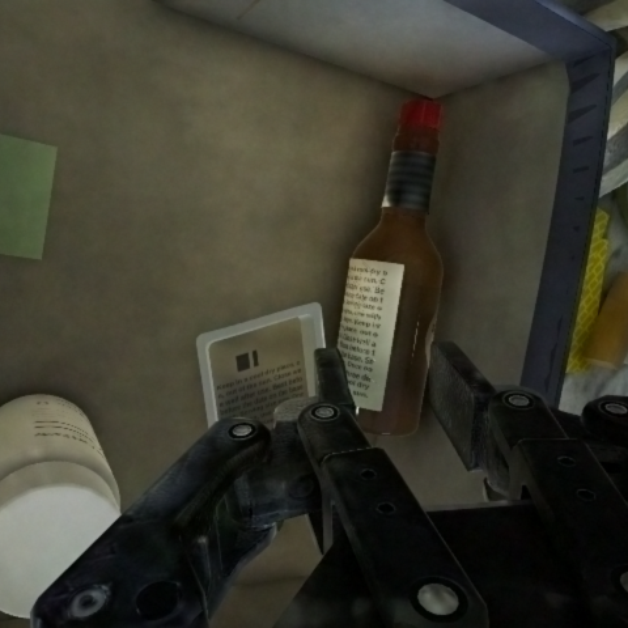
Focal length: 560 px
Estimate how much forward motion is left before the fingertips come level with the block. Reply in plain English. Depth-wise, along the approach, the block lies in front of the fingers by 224 mm.
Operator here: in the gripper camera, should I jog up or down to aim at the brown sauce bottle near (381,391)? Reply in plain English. To aim directly at the brown sauce bottle near (381,391), the end effector must shift, in its own camera frame, down.
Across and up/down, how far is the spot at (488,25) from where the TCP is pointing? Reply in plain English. For a straight-on approach to the spot at (488,25), shift the end effector 61 mm right and 111 mm up.
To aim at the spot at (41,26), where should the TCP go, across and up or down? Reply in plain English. Aiming the tool tip at the spot at (41,26) without moving forward requires 132 mm left and 110 mm up.
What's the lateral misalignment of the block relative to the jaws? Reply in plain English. Lining my fingers up with the block takes a sideways move of 225 mm right.
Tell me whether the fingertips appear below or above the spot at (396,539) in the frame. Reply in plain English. In the frame, the fingertips are above the spot at (396,539).
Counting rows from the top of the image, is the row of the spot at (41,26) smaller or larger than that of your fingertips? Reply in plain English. The row number is smaller for the spot at (41,26).
